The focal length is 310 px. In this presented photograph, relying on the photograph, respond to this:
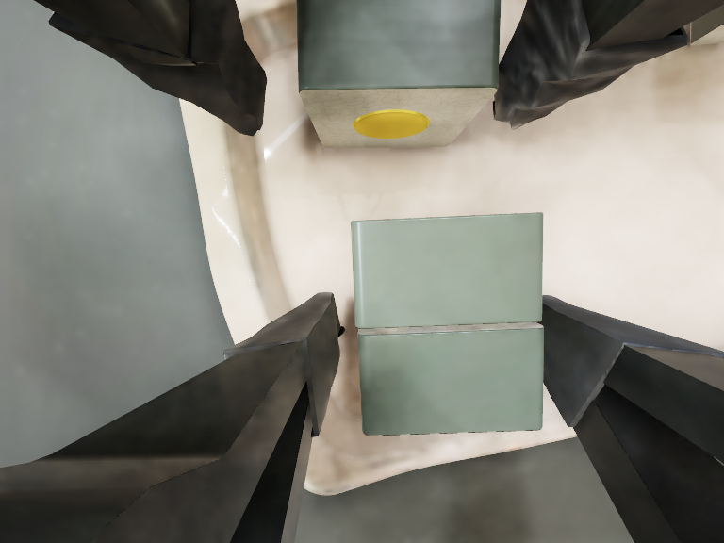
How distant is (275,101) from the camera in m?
0.093

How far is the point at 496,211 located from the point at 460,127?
0.099ft

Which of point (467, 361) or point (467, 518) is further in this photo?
point (467, 518)

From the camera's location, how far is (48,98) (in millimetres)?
97

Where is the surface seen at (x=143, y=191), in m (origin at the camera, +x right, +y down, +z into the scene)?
(-0.069, -0.025, 0.099)

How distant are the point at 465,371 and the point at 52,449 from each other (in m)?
0.141

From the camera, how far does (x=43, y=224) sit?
101 millimetres

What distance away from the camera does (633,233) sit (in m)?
0.096

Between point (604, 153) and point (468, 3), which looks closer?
point (468, 3)

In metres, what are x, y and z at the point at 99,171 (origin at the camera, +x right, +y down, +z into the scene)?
(-0.083, -0.032, 0.099)

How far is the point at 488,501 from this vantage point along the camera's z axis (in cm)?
10.8

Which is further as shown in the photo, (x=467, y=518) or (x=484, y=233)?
(x=467, y=518)

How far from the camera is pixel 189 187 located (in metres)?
0.099

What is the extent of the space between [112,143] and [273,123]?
0.052 metres

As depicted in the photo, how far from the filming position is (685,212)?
0.312ft

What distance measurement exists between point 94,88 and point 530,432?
16.7 cm

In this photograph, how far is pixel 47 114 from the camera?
9.7 cm
